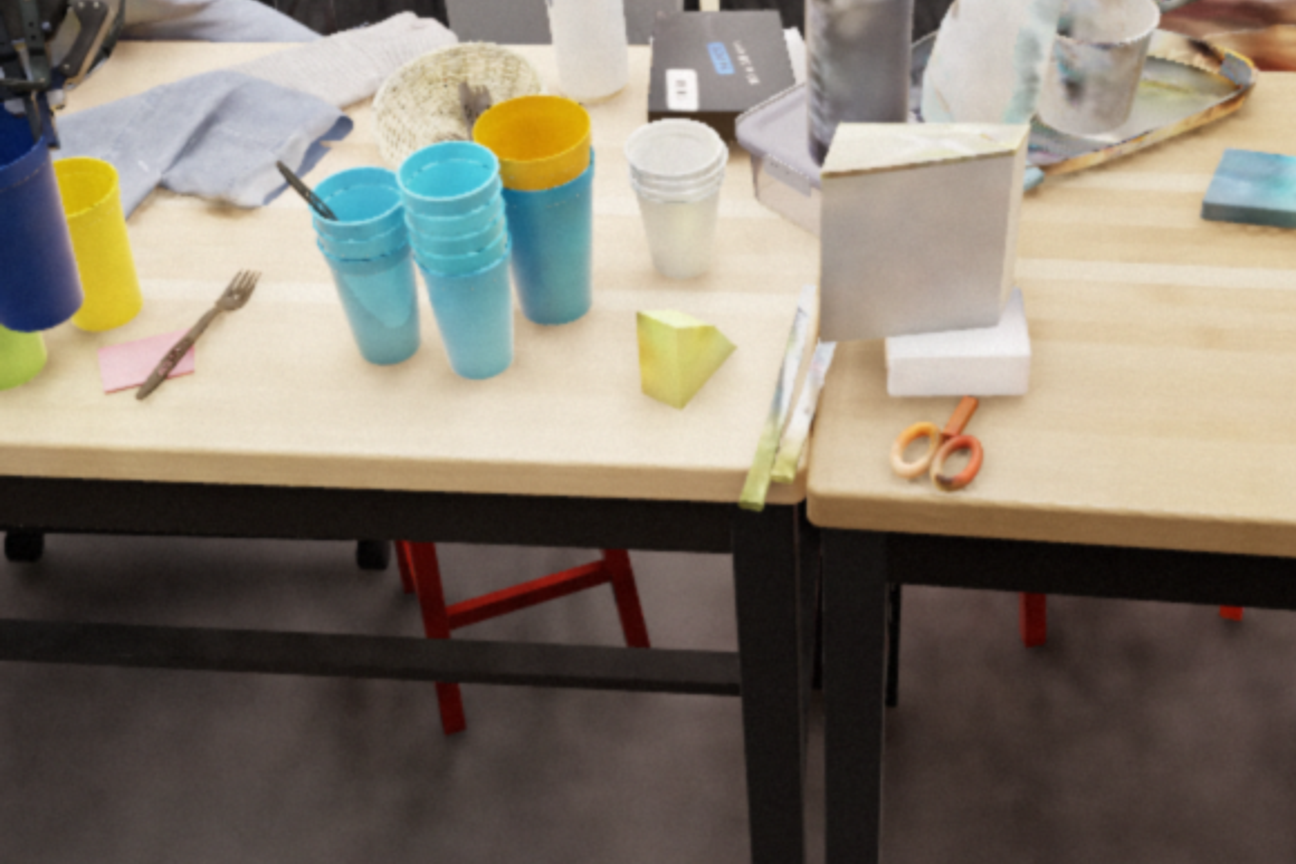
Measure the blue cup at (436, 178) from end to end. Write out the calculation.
Physical size ≈ 7.8 cm
Edges: (396, 178), (498, 178)
Size in the image = 498 - 396 = 102 px
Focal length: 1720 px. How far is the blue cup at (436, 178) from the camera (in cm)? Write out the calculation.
Depth = focal length · physical size / size in the image = 1720 · 7.8 / 102 = 131.5 cm
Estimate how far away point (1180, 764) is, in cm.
218.6
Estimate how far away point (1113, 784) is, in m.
2.170
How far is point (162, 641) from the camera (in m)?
2.028
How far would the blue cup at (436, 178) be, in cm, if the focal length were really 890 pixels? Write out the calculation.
Depth = focal length · physical size / size in the image = 890 · 7.8 / 102 = 68.1 cm
